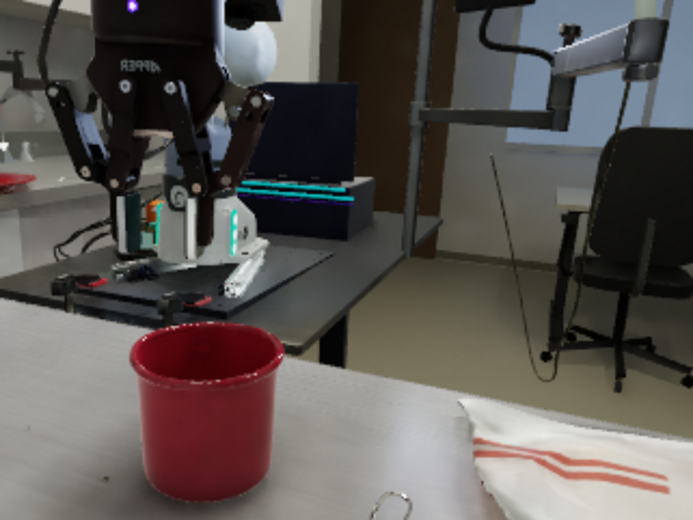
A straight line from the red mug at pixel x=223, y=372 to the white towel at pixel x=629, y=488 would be 25.9 centimeters long.
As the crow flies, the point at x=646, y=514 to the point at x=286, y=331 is 54.5 centimeters.
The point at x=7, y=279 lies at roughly 99.0 centimeters from the camera.
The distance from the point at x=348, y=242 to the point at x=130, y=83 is 106.1 centimeters.
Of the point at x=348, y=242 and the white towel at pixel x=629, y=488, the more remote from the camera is the point at x=348, y=242.
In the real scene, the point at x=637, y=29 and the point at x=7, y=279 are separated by 98.8 centimeters, point to point.
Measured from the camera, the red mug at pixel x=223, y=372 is 39.6 centimeters away.
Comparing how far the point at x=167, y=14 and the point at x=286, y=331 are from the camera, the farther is the point at x=286, y=331.
